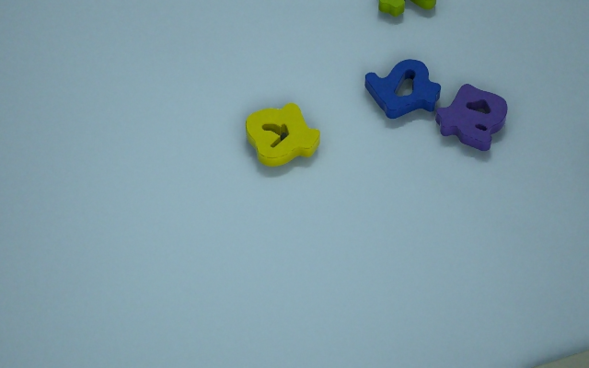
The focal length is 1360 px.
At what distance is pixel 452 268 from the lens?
0.69 meters

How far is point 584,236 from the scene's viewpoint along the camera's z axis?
2.295ft

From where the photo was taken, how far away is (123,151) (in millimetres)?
736

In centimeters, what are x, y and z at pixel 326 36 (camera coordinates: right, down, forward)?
(1.8, -8.5, 78.2)

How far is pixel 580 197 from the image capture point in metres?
0.71

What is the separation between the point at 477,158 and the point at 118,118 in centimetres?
19.7

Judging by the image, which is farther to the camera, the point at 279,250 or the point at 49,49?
the point at 49,49

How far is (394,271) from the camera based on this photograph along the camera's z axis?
2.261ft

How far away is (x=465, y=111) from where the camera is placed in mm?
738

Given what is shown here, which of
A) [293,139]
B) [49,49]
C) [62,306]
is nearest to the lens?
[62,306]

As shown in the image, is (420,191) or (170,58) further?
(170,58)

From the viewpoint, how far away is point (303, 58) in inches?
30.41

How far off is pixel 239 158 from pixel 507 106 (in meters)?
0.15

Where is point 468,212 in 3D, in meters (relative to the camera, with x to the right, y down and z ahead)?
(0.091, 0.015, 0.710)

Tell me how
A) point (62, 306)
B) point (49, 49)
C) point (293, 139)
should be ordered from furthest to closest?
1. point (49, 49)
2. point (293, 139)
3. point (62, 306)

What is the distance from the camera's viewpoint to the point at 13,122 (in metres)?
0.75

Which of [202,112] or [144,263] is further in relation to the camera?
[202,112]

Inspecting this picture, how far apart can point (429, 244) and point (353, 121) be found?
3.47 inches

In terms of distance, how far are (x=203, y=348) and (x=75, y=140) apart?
0.15 meters

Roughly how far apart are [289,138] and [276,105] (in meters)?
0.03

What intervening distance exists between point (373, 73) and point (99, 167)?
15.9 centimetres

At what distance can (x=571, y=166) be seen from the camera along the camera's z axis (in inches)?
28.57

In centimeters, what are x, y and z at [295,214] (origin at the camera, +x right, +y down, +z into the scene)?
(0.1, 1.6, 71.0)
